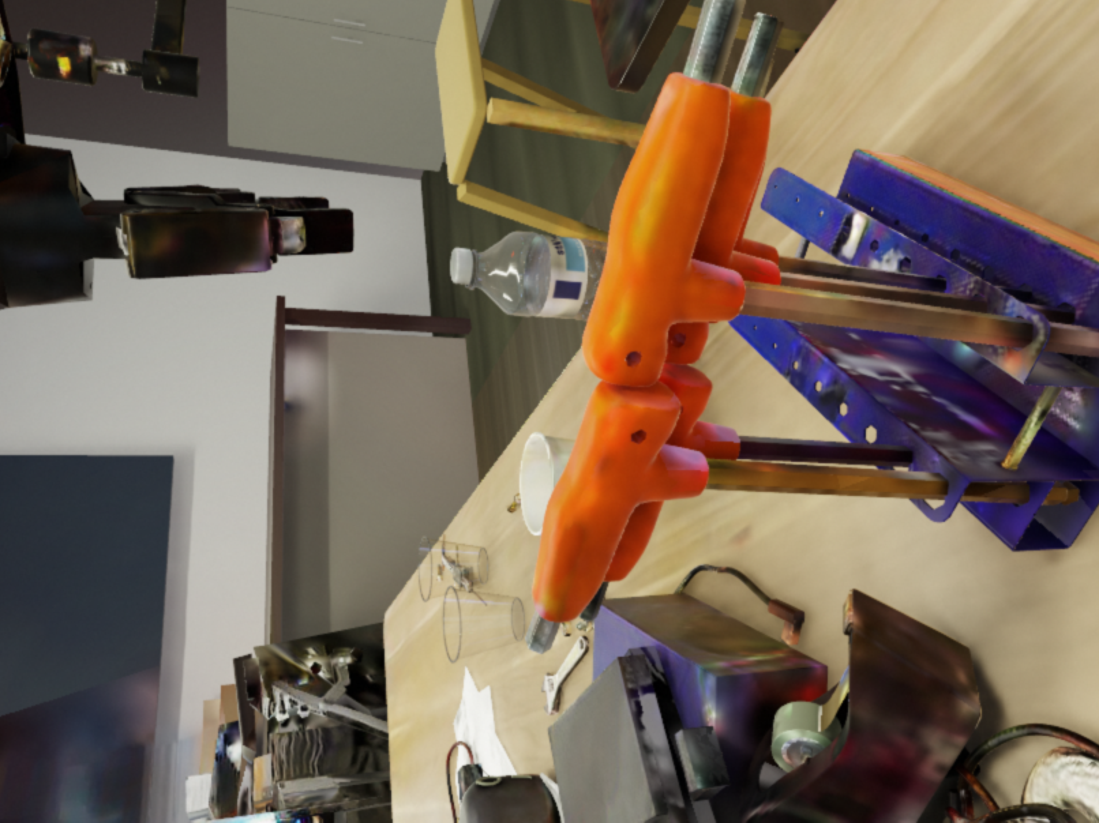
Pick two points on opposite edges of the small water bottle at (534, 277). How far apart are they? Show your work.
Physical size ≈ 6.1 cm
Opposite edges: (530, 316), (540, 234)
Size in the image = √((540 − 530)² + (316 − 234)²) = 83 px
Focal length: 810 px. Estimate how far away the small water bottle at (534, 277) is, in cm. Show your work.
Depth = focal length × physical size / size in the image = 810 × 6.1 / 83 = 59.5 cm
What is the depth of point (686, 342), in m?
0.271
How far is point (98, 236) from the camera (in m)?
0.355
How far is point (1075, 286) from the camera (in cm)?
32.3
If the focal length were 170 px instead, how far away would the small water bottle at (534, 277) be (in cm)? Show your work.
Depth = focal length × physical size / size in the image = 170 × 6.1 / 83 = 12.5 cm
